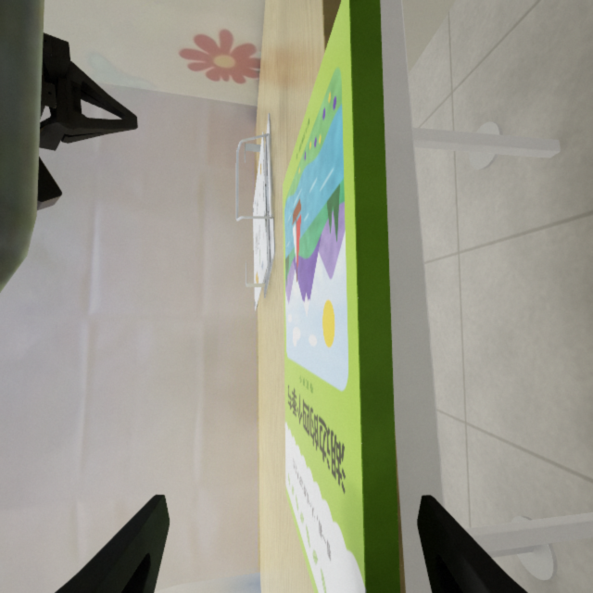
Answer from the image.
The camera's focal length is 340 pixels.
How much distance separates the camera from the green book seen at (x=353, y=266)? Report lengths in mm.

approximately 96 mm

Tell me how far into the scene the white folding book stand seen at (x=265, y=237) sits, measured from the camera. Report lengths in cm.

approximately 43.5 cm

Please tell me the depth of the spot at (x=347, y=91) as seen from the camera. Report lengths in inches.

approximately 4.0 in

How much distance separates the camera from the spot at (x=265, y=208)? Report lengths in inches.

approximately 17.3 in

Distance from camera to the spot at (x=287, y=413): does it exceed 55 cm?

no

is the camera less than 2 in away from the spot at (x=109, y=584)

no

